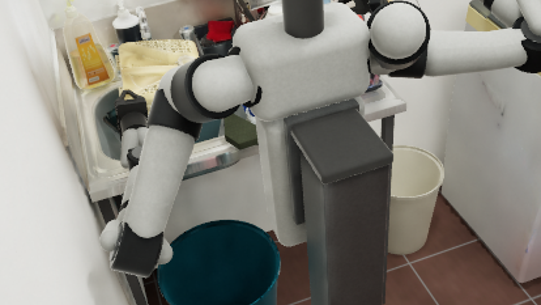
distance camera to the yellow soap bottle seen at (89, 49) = 1.61 meters
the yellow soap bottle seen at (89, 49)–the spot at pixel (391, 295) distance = 1.30 meters
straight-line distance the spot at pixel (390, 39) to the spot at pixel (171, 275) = 1.26 meters
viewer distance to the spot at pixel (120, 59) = 1.49 meters
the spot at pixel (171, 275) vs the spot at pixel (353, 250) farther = the spot at pixel (171, 275)
